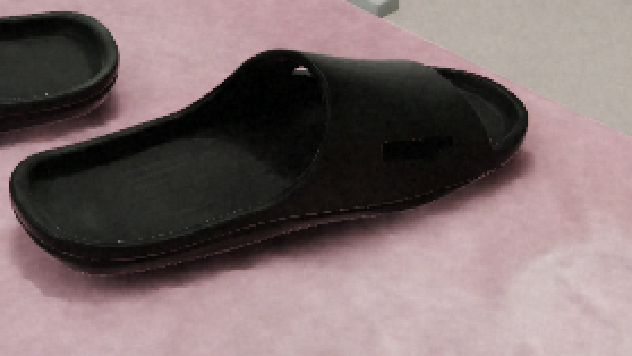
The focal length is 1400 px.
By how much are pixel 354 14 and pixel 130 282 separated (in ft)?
0.982

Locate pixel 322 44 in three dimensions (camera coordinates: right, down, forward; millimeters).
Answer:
(4, -81, 852)

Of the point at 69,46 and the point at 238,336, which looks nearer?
the point at 238,336

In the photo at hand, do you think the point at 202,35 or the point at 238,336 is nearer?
the point at 238,336

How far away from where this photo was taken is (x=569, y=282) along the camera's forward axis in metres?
0.666

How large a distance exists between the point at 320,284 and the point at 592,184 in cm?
17.3

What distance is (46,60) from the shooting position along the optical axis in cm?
78.9

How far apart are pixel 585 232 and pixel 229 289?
0.184 m

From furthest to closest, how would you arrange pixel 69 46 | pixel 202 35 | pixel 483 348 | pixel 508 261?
1. pixel 202 35
2. pixel 69 46
3. pixel 508 261
4. pixel 483 348

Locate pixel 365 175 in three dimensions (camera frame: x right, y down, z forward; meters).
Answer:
(0.024, -0.001, 0.680)

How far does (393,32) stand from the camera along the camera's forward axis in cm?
87.0

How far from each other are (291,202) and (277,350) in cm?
8.2

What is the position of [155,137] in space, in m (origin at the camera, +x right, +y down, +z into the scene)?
(-0.081, -0.021, 0.721)

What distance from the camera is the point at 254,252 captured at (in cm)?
67.5

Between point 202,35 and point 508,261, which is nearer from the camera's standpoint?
point 508,261

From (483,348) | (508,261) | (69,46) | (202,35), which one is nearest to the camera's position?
(483,348)

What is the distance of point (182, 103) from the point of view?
0.786 m

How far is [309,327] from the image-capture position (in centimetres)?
63.0

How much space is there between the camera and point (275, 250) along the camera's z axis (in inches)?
26.66

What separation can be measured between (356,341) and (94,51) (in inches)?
10.31

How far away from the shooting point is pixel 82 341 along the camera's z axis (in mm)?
617

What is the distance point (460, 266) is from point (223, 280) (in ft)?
0.373

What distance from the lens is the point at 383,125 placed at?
0.683 m
